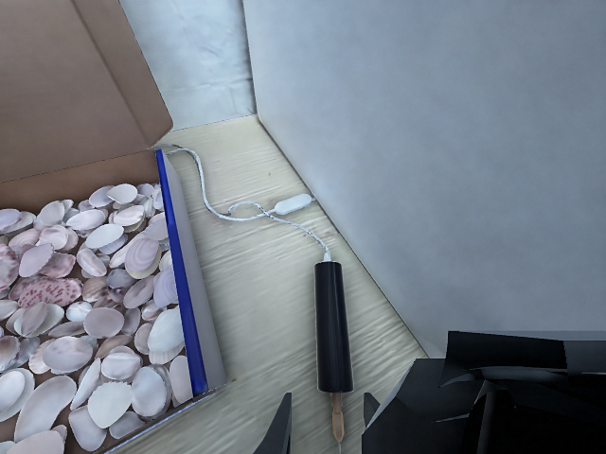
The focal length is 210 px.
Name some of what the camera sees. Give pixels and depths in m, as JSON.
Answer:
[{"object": "white clam shell", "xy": [119, 195], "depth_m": 0.205}, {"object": "pale clam shell", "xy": [67, 349], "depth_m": 0.135}, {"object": "spotted scallop", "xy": [52, 286], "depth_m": 0.160}, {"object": "white cable", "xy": [201, 179], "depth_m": 0.231}]

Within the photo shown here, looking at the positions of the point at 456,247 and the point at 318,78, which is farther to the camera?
the point at 318,78

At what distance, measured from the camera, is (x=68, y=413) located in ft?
0.43

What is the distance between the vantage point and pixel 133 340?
0.15 metres

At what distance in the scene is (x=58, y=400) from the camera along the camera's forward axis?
0.13 m

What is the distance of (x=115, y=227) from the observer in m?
0.19

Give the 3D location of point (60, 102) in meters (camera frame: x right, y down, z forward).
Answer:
(-0.192, -0.098, 0.165)

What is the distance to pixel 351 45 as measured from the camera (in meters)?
0.11

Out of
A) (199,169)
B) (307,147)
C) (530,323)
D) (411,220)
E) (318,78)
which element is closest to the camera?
(530,323)

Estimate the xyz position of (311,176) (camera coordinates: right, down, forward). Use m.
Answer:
(0.008, -0.053, 0.220)

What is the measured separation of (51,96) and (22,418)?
0.22 m

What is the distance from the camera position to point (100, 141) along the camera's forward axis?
7.30 inches

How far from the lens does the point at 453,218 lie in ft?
0.32

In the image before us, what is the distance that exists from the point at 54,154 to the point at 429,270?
0.30 meters

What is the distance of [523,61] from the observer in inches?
2.38

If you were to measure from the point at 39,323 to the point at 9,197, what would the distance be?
126 millimetres

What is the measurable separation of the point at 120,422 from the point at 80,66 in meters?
0.25

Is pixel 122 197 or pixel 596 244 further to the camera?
pixel 122 197
